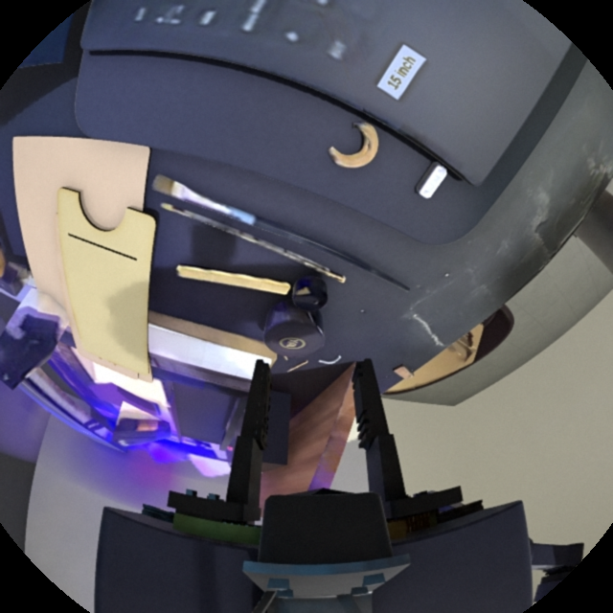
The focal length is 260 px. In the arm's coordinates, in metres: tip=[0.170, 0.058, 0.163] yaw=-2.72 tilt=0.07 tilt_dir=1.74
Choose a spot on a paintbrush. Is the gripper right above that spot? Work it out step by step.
Paintbrush: at (256, 220)
Spot straight below the gripper: (313, 250)
Gap right in the image ≈ -0.037 m
Gap up in the image ≈ 0.028 m
Image right, in the arm's axes = (cos(yaw), sin(yaw)) = (cos(-2.72), sin(-2.72)) = (-0.912, -0.409)
Image up, in the arm's axes = (-sin(yaw), cos(yaw)) = (0.409, -0.912)
Move = gap right × image right + gap up × image up = -0.037 × (-0.912, -0.409) + 0.028 × (0.409, -0.912) = (0.045, -0.010) m
Goal = tip + move = (0.170, 0.058) + (0.045, -0.010) = (0.215, 0.048) m
Distance to move = √(0.045² + (-0.010)²) = 0.046 m
Lined up (within 0.02 m)? 0.046 ≥ 0.02, so no
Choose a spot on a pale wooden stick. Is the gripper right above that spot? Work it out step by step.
Pale wooden stick: at (264, 283)
Spot straight below the gripper: (313, 250)
Gap right in the image ≈ -0.037 m
Gap up in the image ≈ -0.027 m
Image right, in the arm's axes = (cos(yaw), sin(yaw)) = (cos(-2.72), sin(-2.72)) = (-0.912, -0.409)
Image up, in the arm's axes = (-sin(yaw), cos(yaw)) = (0.409, -0.912)
Move = gap right × image right + gap up × image up = -0.037 × (-0.912, -0.409) + (-0.027) × (0.409, -0.912) = (0.023, 0.040) m
Goal = tip + move = (0.170, 0.058) + (0.023, 0.040) = (0.193, 0.098) m
Distance to move = √(0.023² + 0.040²) = 0.046 m
Lined up (within 0.02 m)? 0.046 ≥ 0.02, so no
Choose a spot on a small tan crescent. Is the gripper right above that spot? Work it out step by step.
Small tan crescent: at (362, 160)
Spot straight below the gripper: (313, 250)
Gap right in the image ≈ 0.023 m
Gap up in the image ≈ 0.074 m
Image right, in the arm's axes = (cos(yaw), sin(yaw)) = (cos(-2.72), sin(-2.72)) = (-0.912, -0.409)
Image up, in the arm's axes = (-sin(yaw), cos(yaw)) = (0.409, -0.912)
Move = gap right × image right + gap up × image up = 0.023 × (-0.912, -0.409) + 0.074 × (0.409, -0.912) = (0.009, -0.077) m
Goal = tip + move = (0.170, 0.058) + (0.009, -0.077) = (0.179, -0.019) m
Distance to move = √(0.009² + (-0.077)²) = 0.078 m
Lined up (within 0.02 m)? 0.078 ≥ 0.02, so no
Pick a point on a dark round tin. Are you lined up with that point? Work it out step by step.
Dark round tin: at (307, 334)
Spot straight below the gripper: (313, 250)
Gap right in the image ≈ -0.003 m
Gap up in the image ≈ -0.063 m
Image right, in the arm's axes = (cos(yaw), sin(yaw)) = (cos(-2.72), sin(-2.72)) = (-0.912, -0.409)
Image up, in the arm's axes = (-sin(yaw), cos(yaw)) = (0.409, -0.912)
Move = gap right × image right + gap up × image up = -0.003 × (-0.912, -0.409) + (-0.063) × (0.409, -0.912) = (-0.023, 0.059) m
Goal = tip + move = (0.170, 0.058) + (-0.023, 0.059) = (0.147, 0.117) m
Distance to move = √((-0.023)² + 0.059²) = 0.063 m
Lined up (within 0.02 m)? 0.063 ≥ 0.02, so no
